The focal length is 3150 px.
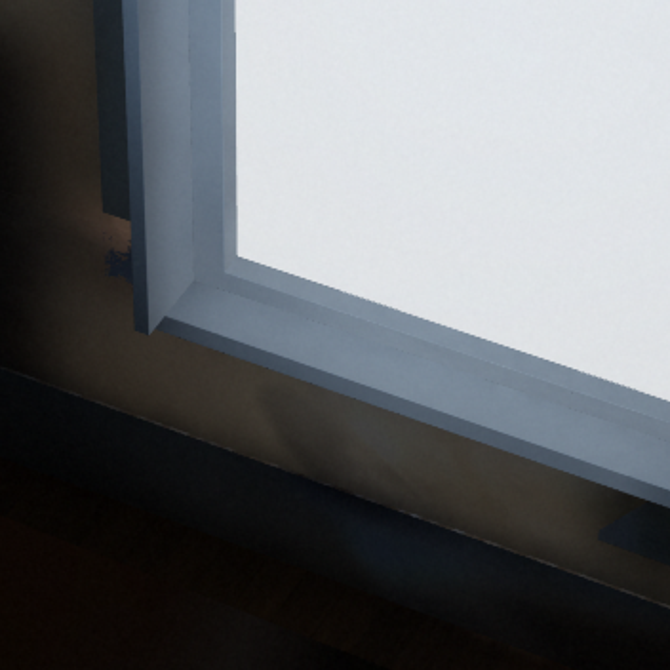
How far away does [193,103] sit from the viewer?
3.59 m

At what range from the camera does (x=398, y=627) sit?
4026 mm

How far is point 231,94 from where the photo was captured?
11.754 ft

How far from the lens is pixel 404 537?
3971 millimetres

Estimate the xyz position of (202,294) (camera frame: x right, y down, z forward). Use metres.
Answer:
(-0.157, -0.049, 3.754)

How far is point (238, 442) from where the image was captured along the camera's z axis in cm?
401.0

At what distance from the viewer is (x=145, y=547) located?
412.4 cm

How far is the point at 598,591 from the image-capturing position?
12.690ft

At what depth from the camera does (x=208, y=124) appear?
3599 millimetres

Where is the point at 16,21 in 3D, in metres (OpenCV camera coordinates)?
(-0.377, -0.370, 3.724)

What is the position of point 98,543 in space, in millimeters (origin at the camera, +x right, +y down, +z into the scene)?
(-310, 272, 4128)

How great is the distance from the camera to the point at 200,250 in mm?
3734
